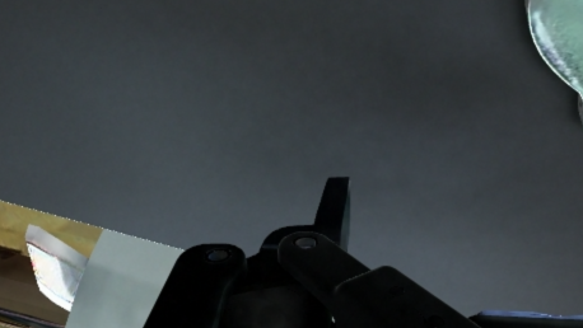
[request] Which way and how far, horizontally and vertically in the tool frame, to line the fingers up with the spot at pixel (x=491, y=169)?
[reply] Go 4.3 cm right and 7.1 cm down.
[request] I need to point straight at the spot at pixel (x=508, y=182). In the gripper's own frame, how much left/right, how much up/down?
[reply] It's 5.7 cm right and 8.2 cm down.
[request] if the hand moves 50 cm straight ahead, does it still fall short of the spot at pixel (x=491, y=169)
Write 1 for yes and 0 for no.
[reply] 0
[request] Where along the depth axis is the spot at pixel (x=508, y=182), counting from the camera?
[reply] It's 38.5 cm away.
